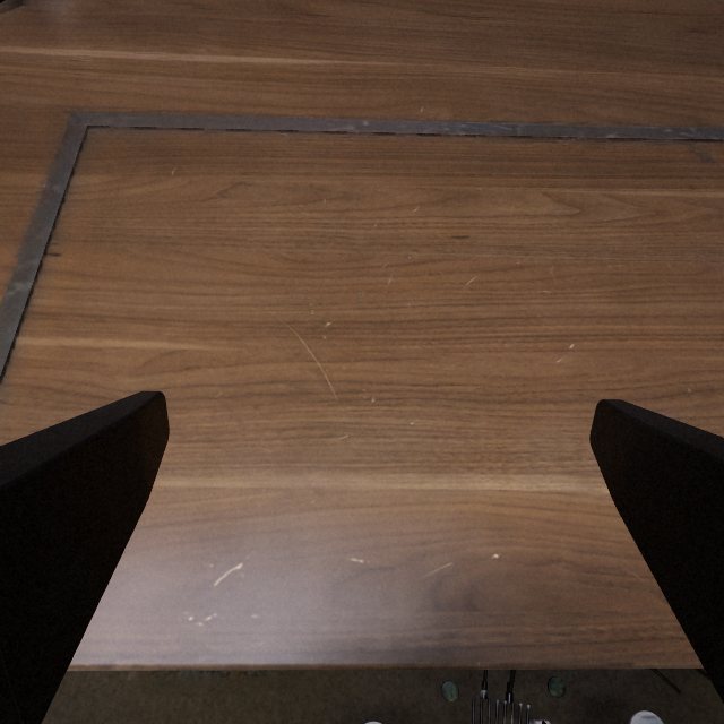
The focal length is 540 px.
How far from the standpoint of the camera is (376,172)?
50.6 centimetres

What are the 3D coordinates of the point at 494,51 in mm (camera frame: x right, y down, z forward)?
(147, -344, 596)

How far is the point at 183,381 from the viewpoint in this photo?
403 mm

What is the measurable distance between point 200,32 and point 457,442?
0.52 metres

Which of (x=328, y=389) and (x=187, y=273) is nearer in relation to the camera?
(x=328, y=389)

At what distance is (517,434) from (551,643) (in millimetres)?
136

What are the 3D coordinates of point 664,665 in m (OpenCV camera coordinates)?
(0.187, 0.188, 0.333)

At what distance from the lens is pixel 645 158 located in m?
0.53

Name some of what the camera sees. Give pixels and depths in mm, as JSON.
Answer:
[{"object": "grey tape strip", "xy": [31, 264], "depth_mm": 440}]

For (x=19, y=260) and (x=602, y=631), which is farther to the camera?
(x=19, y=260)

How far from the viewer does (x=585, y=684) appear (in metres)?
1.09

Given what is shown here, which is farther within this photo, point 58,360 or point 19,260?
point 19,260

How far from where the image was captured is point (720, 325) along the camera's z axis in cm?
44.7

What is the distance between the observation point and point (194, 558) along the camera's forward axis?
0.35 metres

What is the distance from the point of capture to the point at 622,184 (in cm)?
51.4

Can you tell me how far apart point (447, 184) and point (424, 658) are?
15.39 inches

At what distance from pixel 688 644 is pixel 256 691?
3.131 feet

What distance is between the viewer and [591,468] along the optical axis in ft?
1.27
